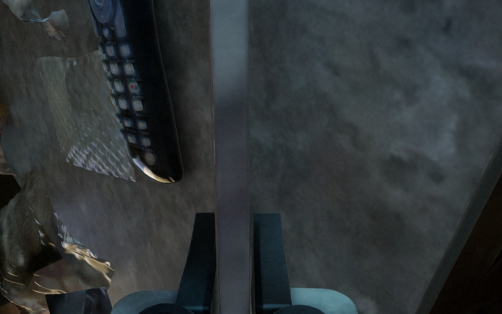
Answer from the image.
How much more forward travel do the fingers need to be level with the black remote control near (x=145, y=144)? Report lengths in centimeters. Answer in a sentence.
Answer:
In the gripper's forward direction, the gap from the tips to the black remote control near (x=145, y=144) measures 15.1 centimeters.
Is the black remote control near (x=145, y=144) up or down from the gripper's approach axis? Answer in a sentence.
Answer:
In the gripper frame, the vertical direction toward the black remote control near (x=145, y=144) is down.
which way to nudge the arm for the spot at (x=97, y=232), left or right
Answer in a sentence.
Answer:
The spot at (x=97, y=232) lies to the gripper's left.
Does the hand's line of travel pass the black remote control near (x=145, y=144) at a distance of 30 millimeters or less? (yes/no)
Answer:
no
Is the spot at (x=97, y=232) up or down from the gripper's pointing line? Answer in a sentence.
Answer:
In the gripper's frame, the vertical direction toward the spot at (x=97, y=232) is down.
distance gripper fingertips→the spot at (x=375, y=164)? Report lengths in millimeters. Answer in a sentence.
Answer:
The Euclidean distance from the gripper fingertips to the spot at (x=375, y=164) is 82 millimeters.
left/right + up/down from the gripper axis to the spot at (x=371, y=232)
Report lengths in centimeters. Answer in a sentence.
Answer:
In the tool frame, pointing the fingers straight at the spot at (x=371, y=232) calls for a shift of 5.0 centimeters right and 3.5 centimeters down.
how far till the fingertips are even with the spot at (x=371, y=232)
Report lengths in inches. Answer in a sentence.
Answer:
Depth-wise, along the approach, the spot at (x=371, y=232) lies in front of the fingers by 2.5 inches.
